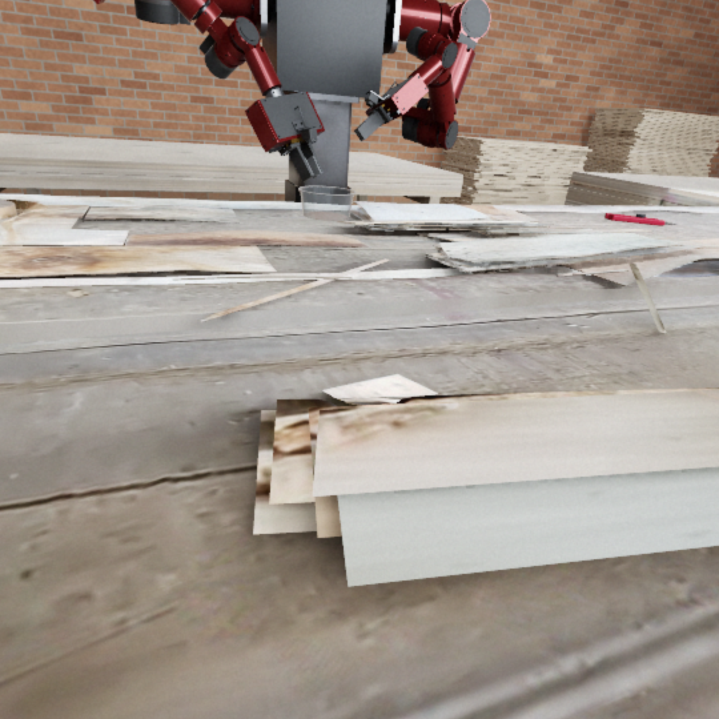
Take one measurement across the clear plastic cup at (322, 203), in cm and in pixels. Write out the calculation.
Actual size ≈ 10.8 cm
Edge pixels: (302, 203), (351, 203)
Size in the image = 351 - 302 = 49 px
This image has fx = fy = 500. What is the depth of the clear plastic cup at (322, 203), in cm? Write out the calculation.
Depth = focal length × actual size / size in the image = 500 × 10.8 / 49 = 110.2 cm
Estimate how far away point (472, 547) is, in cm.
22.7
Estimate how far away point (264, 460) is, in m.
0.304
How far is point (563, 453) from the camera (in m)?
0.288
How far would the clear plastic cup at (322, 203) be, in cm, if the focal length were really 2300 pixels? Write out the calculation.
Depth = focal length × actual size / size in the image = 2300 × 10.8 / 49 = 506.9 cm
